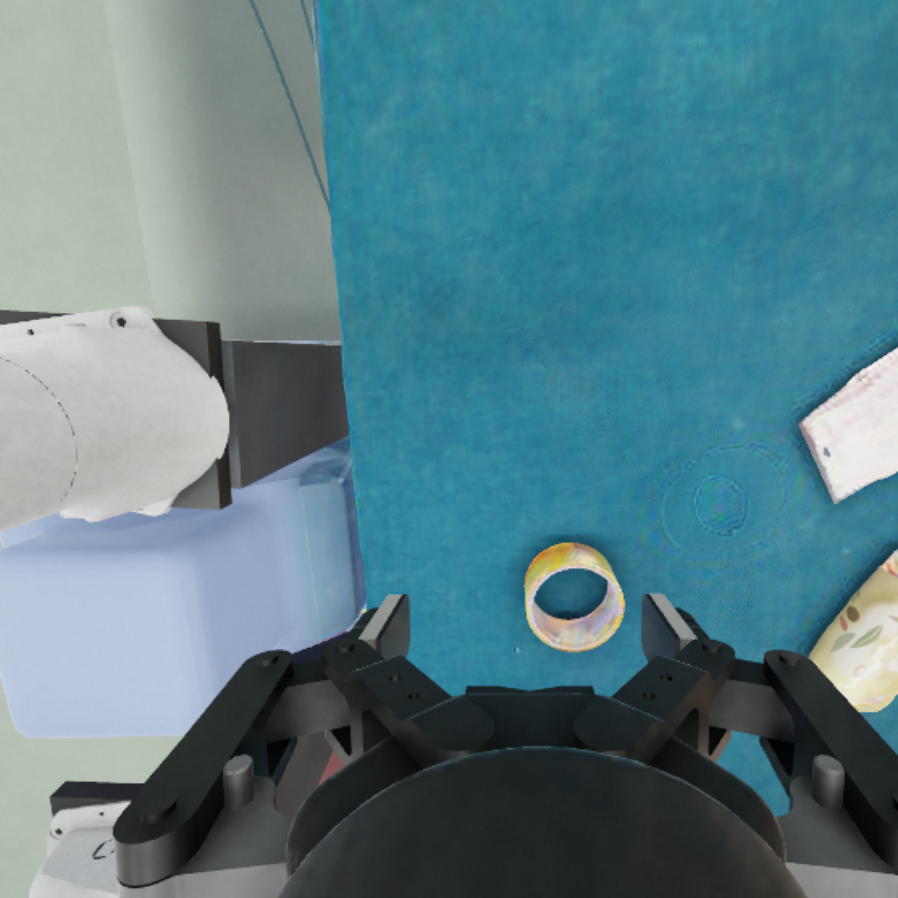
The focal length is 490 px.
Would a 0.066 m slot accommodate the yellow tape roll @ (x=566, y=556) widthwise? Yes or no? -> no
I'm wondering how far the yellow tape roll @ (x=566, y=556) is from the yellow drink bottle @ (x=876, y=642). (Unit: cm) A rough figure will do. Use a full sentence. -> As the crow flies, the yellow drink bottle @ (x=876, y=642) to the yellow tape roll @ (x=566, y=556) is 30 cm.
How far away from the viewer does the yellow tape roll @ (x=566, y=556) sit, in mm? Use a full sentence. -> The yellow tape roll @ (x=566, y=556) sits 452 mm from the camera.
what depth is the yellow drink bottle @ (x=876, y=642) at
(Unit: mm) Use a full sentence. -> The distance from the camera to the yellow drink bottle @ (x=876, y=642) is 452 mm.
